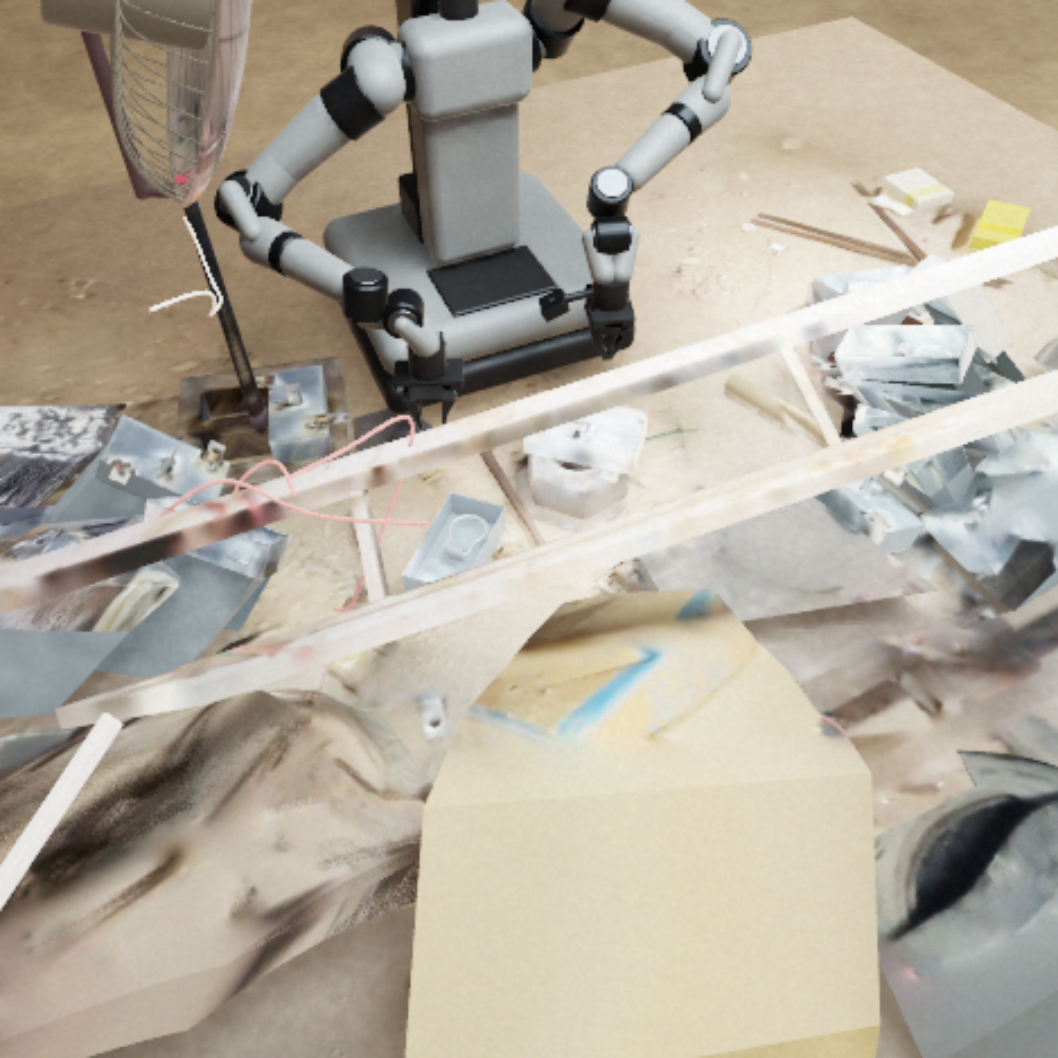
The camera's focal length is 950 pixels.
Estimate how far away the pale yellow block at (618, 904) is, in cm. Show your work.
True size ≈ 46.9 cm
Edges: (417, 904), (875, 904)
Size in pixels = 875 - 417 = 458 px
Depth = focal length * true size / size in pixels = 950 * 46.9 / 458 = 97.3 cm
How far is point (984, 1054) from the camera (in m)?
0.959
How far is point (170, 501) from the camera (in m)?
1.429
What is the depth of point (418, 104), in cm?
148.8
